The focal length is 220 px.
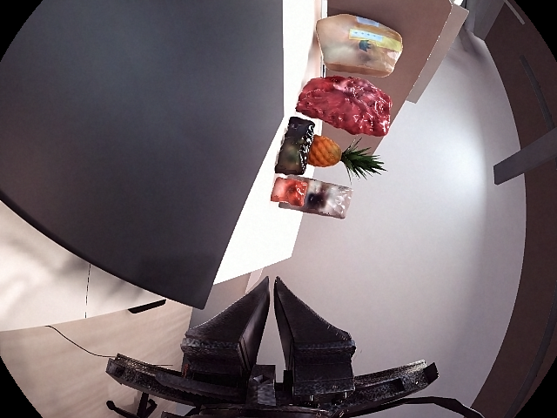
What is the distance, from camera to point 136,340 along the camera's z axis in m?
1.01

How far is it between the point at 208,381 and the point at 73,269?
83mm

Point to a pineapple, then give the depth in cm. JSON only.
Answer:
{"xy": [325, 154], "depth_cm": 45.6}

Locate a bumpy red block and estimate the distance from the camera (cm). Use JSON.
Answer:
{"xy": [359, 111], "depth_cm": 40.3}

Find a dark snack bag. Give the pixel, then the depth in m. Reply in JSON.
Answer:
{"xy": [296, 128], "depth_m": 0.398}

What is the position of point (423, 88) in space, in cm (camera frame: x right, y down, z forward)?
(71.1, -59.2, 78.3)

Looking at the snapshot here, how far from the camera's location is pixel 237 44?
0.11m

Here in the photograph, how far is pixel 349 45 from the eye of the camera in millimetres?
384

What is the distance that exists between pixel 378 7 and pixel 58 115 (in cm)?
66.8

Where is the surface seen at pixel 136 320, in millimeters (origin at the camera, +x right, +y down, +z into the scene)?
(-878, 690, 1014)

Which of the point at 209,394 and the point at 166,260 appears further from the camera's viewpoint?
the point at 166,260

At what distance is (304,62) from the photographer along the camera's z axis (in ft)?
1.33

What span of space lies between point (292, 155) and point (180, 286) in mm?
319

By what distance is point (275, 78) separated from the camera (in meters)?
0.20

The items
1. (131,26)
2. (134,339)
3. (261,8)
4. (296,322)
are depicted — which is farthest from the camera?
(134,339)

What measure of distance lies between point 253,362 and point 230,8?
199 millimetres

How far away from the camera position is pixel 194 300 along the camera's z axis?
134mm

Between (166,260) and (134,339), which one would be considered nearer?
(166,260)

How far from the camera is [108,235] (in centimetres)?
5.8

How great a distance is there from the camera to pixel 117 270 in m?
0.06
